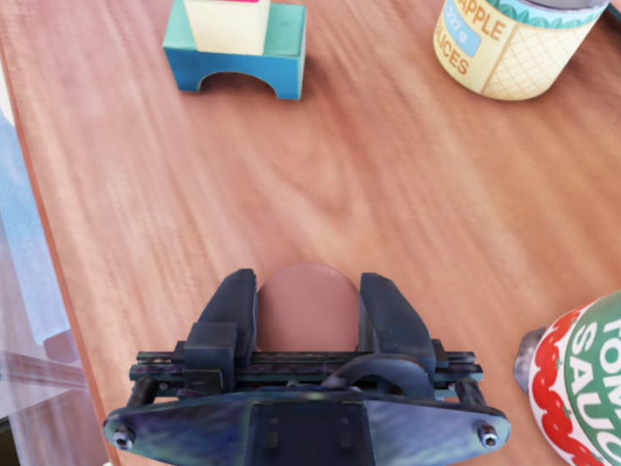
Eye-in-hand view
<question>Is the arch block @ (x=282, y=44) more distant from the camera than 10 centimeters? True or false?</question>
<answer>true</answer>
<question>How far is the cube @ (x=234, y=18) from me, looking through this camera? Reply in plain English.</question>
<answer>Relative to the camera, the cube @ (x=234, y=18) sits at a depth of 18.9 centimeters.</answer>
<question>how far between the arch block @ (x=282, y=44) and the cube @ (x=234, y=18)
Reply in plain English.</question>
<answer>A straight line from the arch block @ (x=282, y=44) to the cube @ (x=234, y=18) would be 2.8 centimeters long.</answer>
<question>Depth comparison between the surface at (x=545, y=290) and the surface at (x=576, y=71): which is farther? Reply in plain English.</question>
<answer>Of the surface at (x=545, y=290) and the surface at (x=576, y=71), the one farther from the camera is the surface at (x=576, y=71).</answer>
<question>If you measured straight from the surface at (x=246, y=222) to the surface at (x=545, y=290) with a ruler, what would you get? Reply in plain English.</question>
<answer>The surface at (x=246, y=222) and the surface at (x=545, y=290) sit about 13.2 centimeters from each other.</answer>
